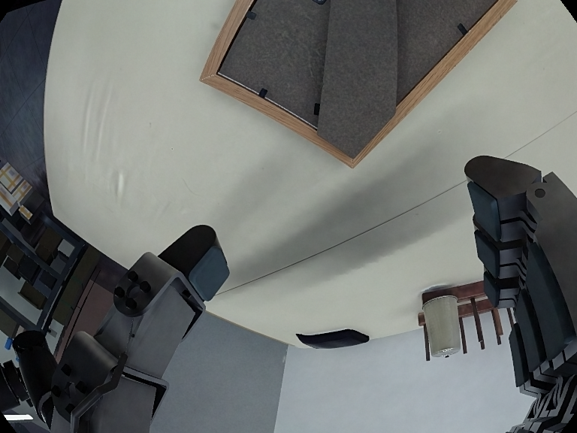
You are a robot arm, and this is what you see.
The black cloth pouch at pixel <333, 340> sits 0.51 m from the camera.
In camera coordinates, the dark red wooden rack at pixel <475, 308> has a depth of 0.28 m.
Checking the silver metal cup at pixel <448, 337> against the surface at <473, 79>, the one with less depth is the surface at <473, 79>.
